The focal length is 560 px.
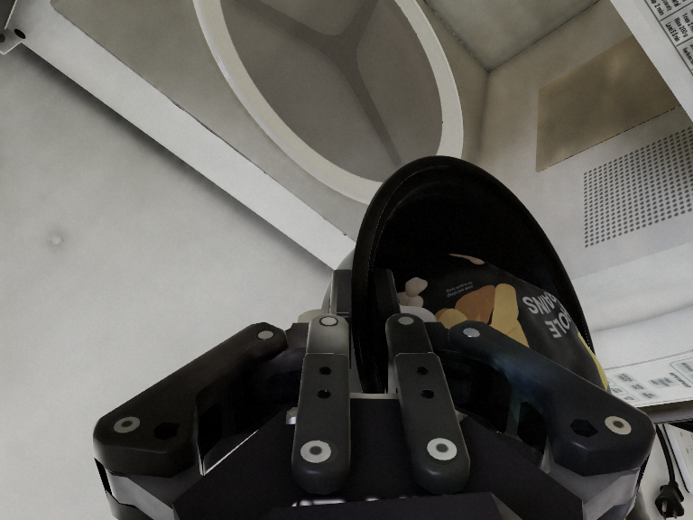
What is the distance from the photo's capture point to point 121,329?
0.33m

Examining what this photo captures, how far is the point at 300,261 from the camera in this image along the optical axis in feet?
1.45

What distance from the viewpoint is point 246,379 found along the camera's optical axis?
16.9 cm

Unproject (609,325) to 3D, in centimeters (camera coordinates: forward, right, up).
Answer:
(41.5, 19.7, -4.9)

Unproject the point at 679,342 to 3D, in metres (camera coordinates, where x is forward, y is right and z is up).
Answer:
(0.368, 0.221, -0.055)

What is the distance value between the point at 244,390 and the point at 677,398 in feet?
1.25

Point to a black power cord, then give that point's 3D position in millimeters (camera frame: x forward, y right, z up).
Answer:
(669,506), at (700, 407, -311)

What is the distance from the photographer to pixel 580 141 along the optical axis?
0.46m

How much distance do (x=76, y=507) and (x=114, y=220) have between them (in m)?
0.16

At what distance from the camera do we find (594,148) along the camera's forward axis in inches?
17.36

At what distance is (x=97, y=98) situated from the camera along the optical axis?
1.206 ft

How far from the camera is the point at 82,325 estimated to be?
12.38 inches

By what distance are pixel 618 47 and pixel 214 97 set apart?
1.182 feet

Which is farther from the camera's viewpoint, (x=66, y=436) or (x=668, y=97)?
(x=668, y=97)

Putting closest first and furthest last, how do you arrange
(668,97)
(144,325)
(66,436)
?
(66,436) → (144,325) → (668,97)

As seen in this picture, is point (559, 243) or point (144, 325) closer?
point (144, 325)

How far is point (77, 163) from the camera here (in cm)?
34.3

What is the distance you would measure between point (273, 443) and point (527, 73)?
1.821ft
